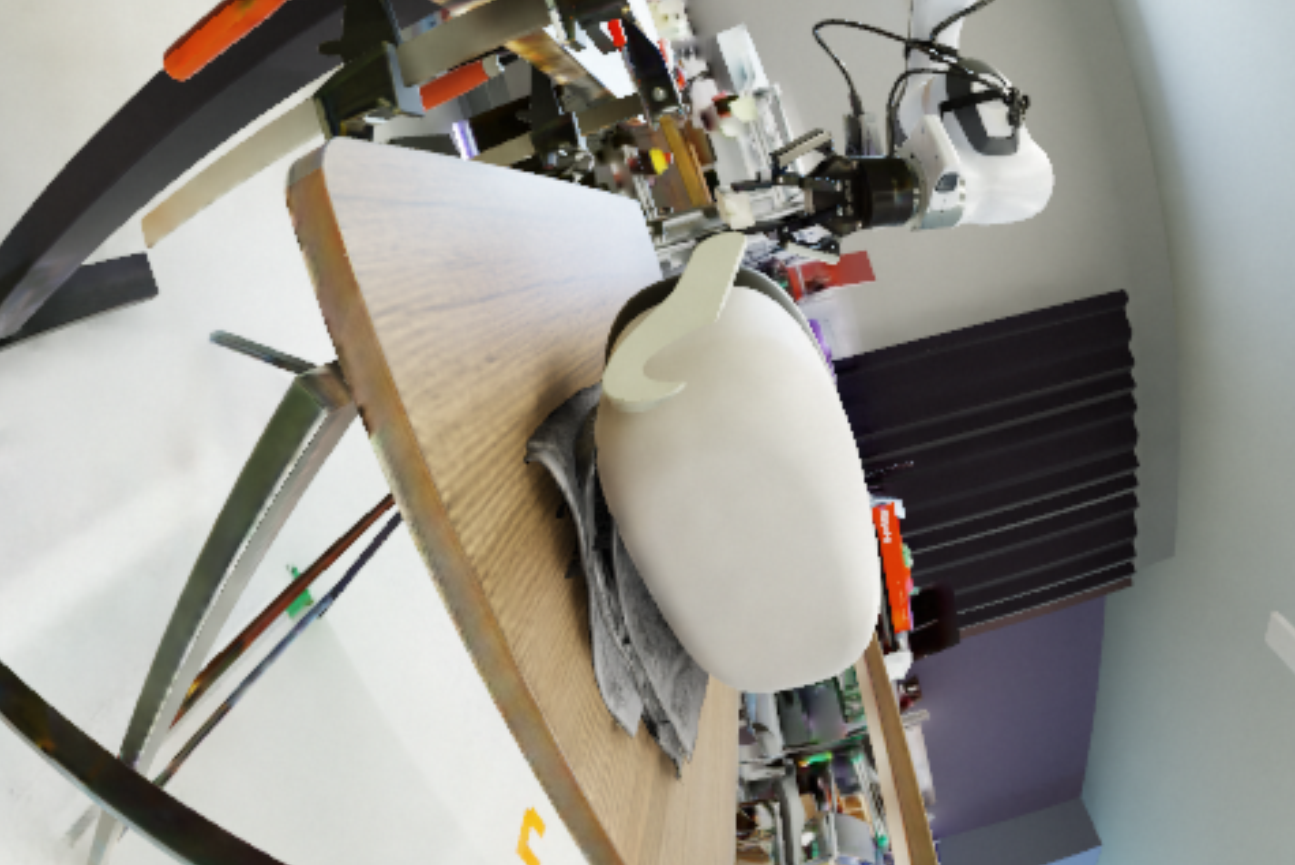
Test: the headset at (693, 451) width greater than 2 inches? (Y/N) Y
I want to know how far the headset at (693, 451) is from the camera. 8.6 inches
Whats the length of the headset at (693, 451) 7.8 inches
